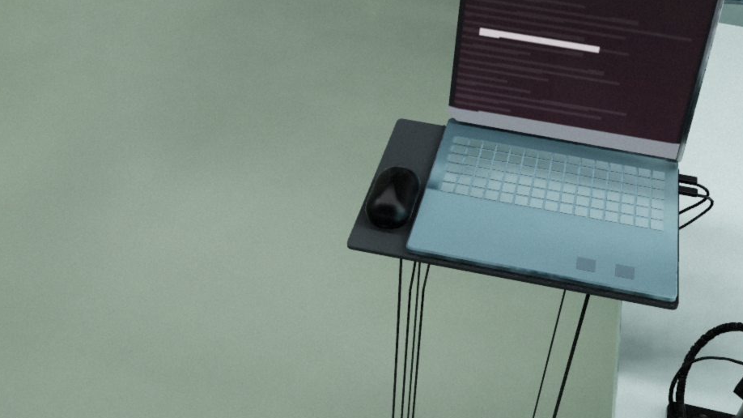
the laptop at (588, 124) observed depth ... 40.5 in
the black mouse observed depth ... 36.2 in
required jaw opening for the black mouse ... 2.1 in
